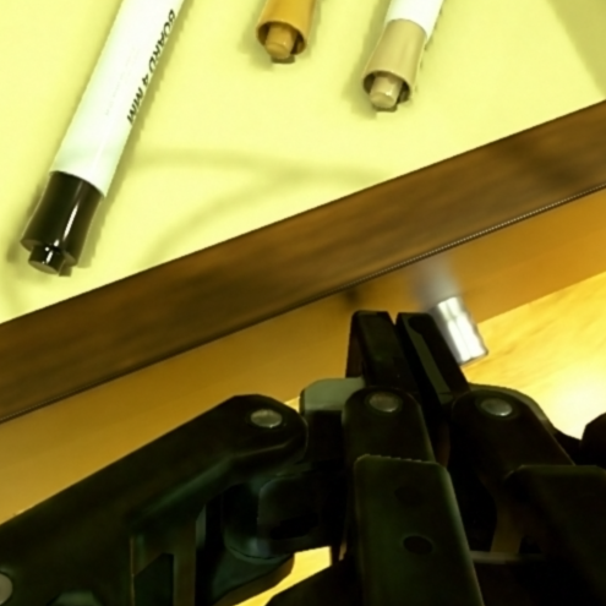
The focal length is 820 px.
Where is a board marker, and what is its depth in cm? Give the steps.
Location: (127, 55)
Opposite edges: (100, 55), (150, 77)
Size in the image = sqrt((150 - 100)^2 + (77 - 55)^2) = 55 px
True size: about 1.7 cm
Depth = focal length * true size / size in the image = 820 * 1.7 / 55 = 25.3 cm
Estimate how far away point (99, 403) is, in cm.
15.2
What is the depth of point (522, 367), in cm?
127.4
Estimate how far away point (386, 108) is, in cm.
28.0
